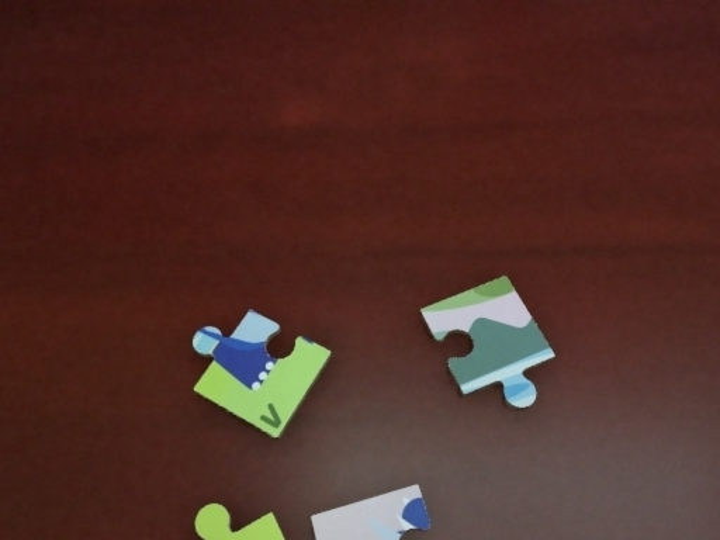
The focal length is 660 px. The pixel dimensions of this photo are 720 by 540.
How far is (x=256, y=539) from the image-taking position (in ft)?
0.556

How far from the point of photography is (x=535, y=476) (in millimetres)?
177

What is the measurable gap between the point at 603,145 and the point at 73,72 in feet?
0.676

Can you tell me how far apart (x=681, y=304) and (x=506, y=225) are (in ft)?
0.189

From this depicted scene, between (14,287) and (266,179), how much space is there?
0.294 ft

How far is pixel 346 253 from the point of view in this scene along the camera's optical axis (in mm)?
215

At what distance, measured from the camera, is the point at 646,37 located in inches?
10.12

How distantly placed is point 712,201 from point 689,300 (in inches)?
1.55

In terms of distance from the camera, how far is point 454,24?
0.267m

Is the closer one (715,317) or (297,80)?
(715,317)

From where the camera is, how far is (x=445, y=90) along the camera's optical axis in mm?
249

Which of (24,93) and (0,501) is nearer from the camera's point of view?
(0,501)

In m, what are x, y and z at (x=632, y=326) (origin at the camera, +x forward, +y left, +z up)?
(0.197, -0.081, -0.017)

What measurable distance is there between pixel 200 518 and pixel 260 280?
0.073 meters

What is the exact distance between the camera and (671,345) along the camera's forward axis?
0.193 m

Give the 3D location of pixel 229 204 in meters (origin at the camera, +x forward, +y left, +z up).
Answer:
(0.227, 0.045, 0.023)

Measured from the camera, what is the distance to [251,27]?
272 millimetres

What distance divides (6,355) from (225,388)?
0.235 ft

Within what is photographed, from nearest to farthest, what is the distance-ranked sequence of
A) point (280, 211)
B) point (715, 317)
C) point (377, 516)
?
point (377, 516)
point (715, 317)
point (280, 211)

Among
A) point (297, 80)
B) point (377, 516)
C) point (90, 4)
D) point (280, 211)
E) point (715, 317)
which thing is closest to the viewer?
point (377, 516)

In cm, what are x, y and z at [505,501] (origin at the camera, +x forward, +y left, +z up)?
(17.4, -3.8, -6.1)

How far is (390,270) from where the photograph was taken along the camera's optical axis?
8.30 inches

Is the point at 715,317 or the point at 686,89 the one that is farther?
the point at 686,89
